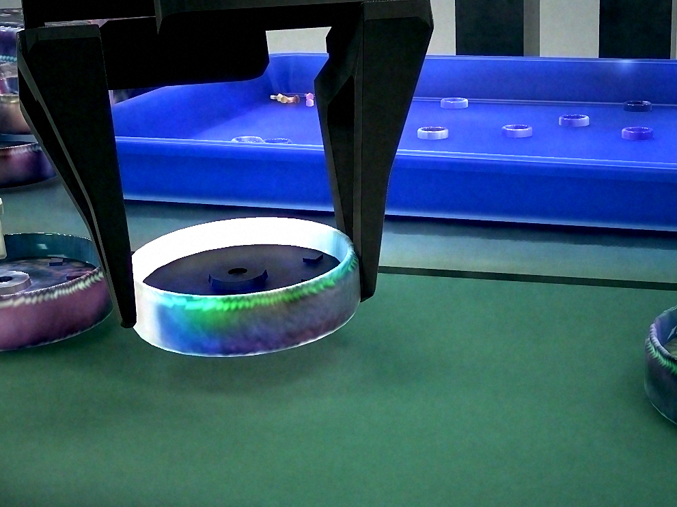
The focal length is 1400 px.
Estimate the real-world distance between the small purple-blue ring at (645, 132) and the spot at pixel (464, 276). Answer in inches.
=> The distance is about 7.9 inches.
Give me the range from the camera to the spot at pixel (310, 250). Answer in inches.
=> I'd say 15.9 inches.
how far between the spot at pixel (644, 71) and the spot at pixel (583, 156)
Answer in inches.
=> Straight line: 5.4 inches.
Give me the difference in range between the spot at pixel (644, 71) and the spot at pixel (674, 316), the first being farther. Answer in inches.
=> The spot at pixel (644, 71) is farther by 13.2 inches.
Estimate how far from the lens the small purple-blue ring at (645, 132) is. Answer in inches.
=> Looks like 24.2 inches.
Find the difference in distance from the camera, the spot at pixel (583, 156) versus the spot at pixel (464, 276). Answer in inches.
=> 5.4 inches more distance.
please estimate depth for the spot at pixel (652, 68)
Answer in inches.
=> The camera is 27.6 inches from the spot at pixel (652, 68).
